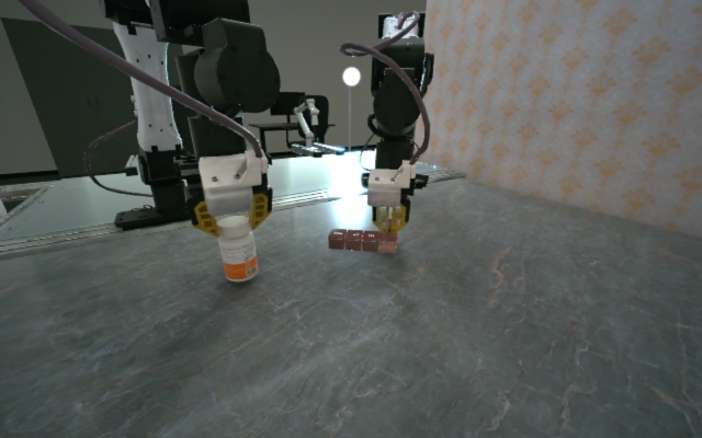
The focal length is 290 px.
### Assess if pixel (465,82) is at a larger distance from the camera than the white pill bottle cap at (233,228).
yes

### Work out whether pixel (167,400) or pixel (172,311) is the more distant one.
pixel (172,311)

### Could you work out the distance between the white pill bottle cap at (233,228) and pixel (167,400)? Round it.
7 inches

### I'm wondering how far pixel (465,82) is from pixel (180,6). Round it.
38 inches

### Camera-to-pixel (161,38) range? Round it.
11 inches

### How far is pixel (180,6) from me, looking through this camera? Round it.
10 inches

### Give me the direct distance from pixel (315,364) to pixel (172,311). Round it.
8 inches

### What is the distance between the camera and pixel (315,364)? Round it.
11 inches

